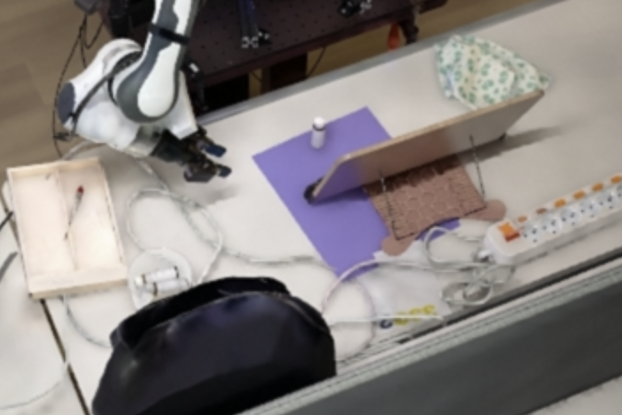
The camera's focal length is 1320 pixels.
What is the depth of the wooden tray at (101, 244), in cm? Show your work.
Physical span ≈ 18.7 cm
Opposite edges: (17, 235), (114, 218)
Span in the image = √((114 - 17)² + (235 - 218)²) = 98 px
Depth = focal length × physical span / span in the image = 1320 × 18.7 / 98 = 251.9 cm
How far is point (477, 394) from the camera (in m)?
2.04
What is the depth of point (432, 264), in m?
2.40
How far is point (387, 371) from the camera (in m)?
1.83
